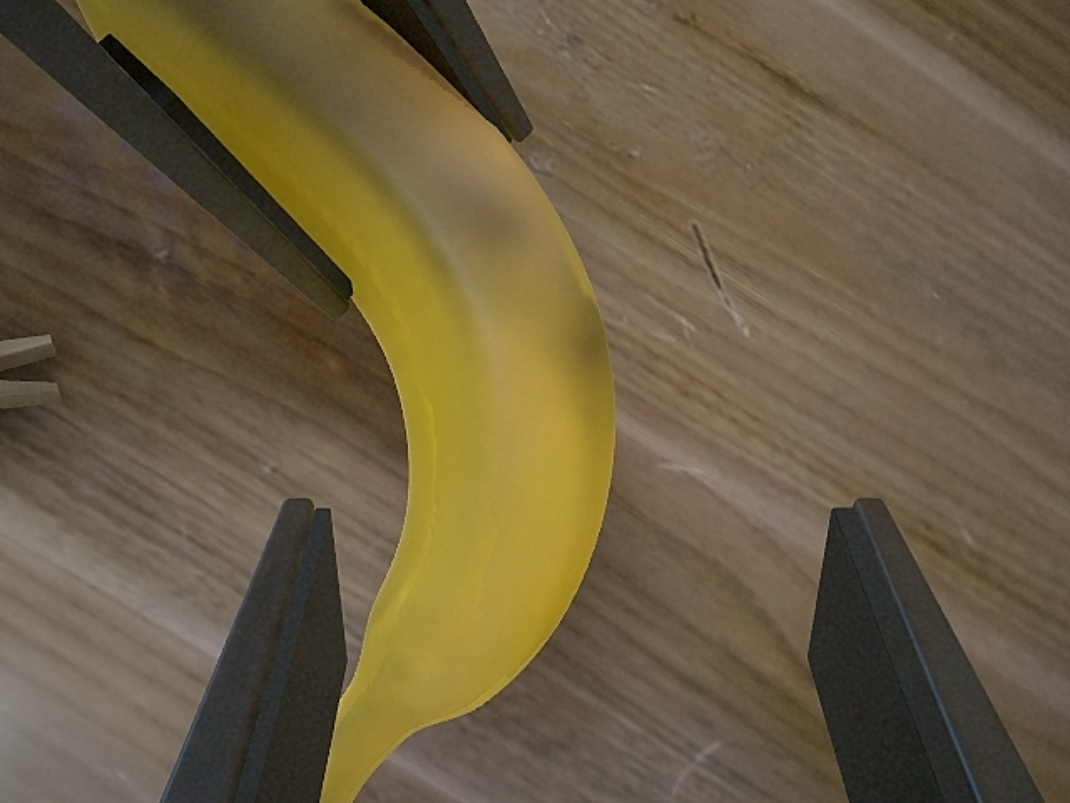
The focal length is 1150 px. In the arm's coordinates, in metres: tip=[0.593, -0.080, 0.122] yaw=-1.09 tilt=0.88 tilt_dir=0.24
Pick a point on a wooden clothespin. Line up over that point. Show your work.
Wooden clothespin: at (22, 397)
Spot straight below the gripper: (515, 615)
Offset right in the picture: about -0.097 m
Offset up in the picture: about 0.058 m
Picture right, in the arm's axes = (cos(yaw), sin(yaw)) = (cos(-1.09), sin(-1.09)) = (0.462, -0.887)
Picture up, in the arm's axes = (-sin(yaw), cos(yaw)) = (0.887, 0.462)
Move = offset right * picture right + offset up * picture up = -0.097 * (0.462, -0.887) + 0.058 * (0.887, 0.462) = (0.007, 0.113) m
New position = tip + move = (0.593, -0.080) + (0.007, 0.113) = (0.600, 0.033) m
Length of the move = sqrt(0.007^2 + 0.113^2) = 0.113 m
Lined up already (within 0.02 m)? 0.113 >= 0.02, so no
